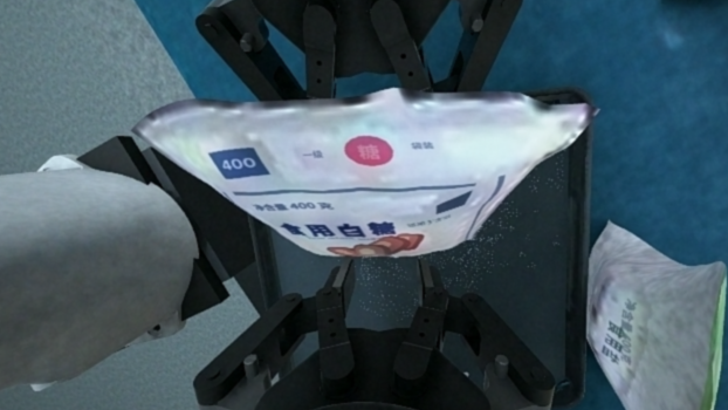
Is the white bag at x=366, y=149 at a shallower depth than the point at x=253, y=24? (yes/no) Yes.
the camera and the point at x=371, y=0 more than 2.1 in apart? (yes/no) Yes.
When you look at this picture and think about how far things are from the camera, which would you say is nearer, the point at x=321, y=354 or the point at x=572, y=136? It looks like the point at x=572, y=136 is nearer.
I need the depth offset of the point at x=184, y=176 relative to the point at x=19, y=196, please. The point at x=184, y=176 sits 3.2 in further back.
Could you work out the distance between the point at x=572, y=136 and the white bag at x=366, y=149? I'd say 2.8 in.
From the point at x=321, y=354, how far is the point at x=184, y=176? I'd say 10.1 in.
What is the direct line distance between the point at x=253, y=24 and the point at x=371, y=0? Looks like 2.2 in.
